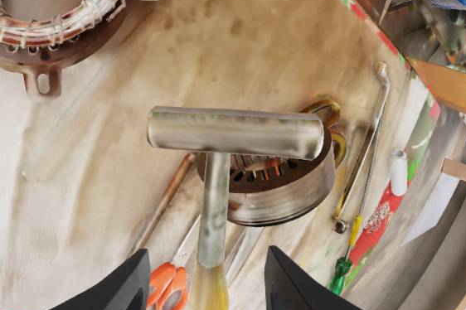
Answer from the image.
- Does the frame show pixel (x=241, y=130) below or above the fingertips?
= above
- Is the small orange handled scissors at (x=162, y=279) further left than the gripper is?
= yes
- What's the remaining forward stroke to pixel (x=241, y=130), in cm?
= 1.5
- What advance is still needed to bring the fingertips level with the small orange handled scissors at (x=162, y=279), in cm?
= 10.9
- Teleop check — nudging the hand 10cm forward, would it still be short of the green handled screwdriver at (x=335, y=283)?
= yes
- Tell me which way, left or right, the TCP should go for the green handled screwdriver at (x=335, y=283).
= right
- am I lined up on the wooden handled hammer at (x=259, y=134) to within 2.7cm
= no
